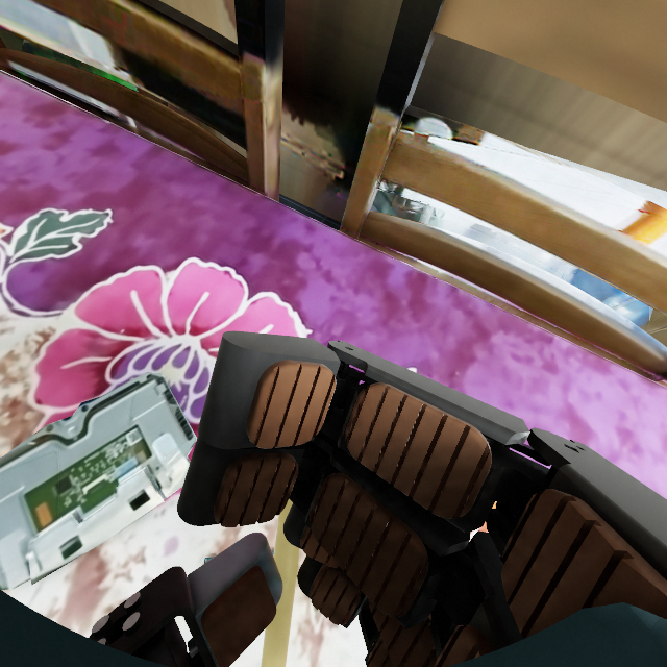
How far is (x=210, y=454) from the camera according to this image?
0.170 ft

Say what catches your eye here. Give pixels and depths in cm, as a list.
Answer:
- silver touchpad bracket [87, 505]: 15.5 cm

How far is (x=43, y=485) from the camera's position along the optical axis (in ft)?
0.512

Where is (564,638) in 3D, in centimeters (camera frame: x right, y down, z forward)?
(0.9, 1.2, 1.0)

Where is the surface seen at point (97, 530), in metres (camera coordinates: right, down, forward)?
(-0.138, 0.115, 0.149)

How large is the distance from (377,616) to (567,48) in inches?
12.29

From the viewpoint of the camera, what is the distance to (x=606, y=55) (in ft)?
0.538

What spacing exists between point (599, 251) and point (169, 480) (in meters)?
0.417

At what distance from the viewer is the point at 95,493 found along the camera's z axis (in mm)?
158

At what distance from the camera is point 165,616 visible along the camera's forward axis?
0.221 feet

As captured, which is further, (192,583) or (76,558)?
(76,558)

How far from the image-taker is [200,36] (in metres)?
0.229

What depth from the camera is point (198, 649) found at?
0.071 metres

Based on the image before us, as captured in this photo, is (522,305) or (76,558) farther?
(522,305)

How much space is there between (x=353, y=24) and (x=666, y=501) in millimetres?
1177

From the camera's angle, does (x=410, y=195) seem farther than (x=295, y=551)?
Yes

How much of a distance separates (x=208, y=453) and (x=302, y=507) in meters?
0.032

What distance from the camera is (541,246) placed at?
10.55 inches
